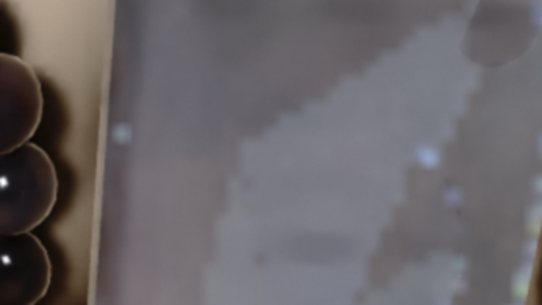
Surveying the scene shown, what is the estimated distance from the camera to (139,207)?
0.298 ft

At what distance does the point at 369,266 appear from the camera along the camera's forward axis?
94mm

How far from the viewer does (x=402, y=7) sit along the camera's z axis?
0.09 meters

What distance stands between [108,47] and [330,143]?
0.87 inches

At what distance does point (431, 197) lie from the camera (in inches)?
3.64

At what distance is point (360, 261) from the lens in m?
0.09

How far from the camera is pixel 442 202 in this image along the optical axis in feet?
0.30

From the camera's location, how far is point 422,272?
0.09 m

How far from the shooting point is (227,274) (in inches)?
3.67

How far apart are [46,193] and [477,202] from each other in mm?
57

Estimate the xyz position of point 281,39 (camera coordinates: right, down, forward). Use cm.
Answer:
(0.1, -1.0, 8.8)

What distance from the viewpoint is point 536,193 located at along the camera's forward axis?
93 millimetres

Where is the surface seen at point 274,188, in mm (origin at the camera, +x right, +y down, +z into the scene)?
(0, 3, 91)

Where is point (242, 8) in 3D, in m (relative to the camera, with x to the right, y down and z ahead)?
(-0.003, -0.013, 0.087)
